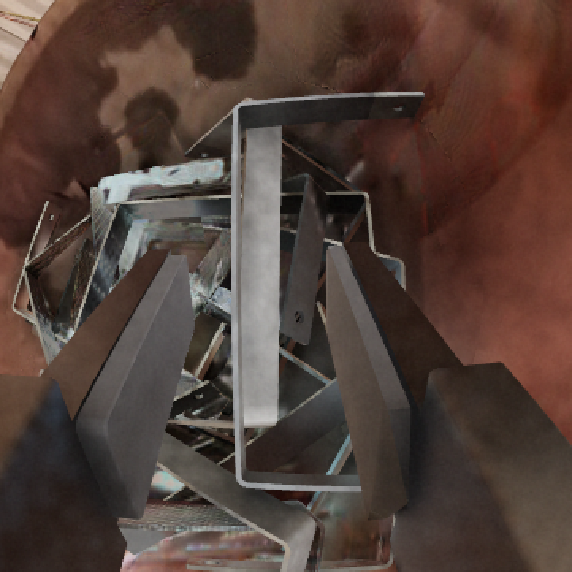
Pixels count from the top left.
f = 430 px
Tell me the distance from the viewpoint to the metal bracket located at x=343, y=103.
roughly 164 millimetres
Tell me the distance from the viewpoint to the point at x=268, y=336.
roughly 164 millimetres
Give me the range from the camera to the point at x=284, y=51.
roughly 206 millimetres
